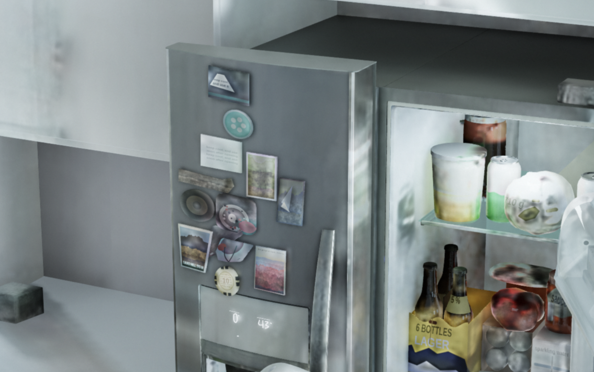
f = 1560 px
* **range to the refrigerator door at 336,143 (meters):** 2.83
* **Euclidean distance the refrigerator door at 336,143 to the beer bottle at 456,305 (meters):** 0.45
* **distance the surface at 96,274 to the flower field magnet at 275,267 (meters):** 1.26
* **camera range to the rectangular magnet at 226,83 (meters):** 2.90
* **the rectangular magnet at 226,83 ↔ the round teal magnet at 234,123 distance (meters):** 0.08
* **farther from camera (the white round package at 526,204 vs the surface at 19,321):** surface at 19,321
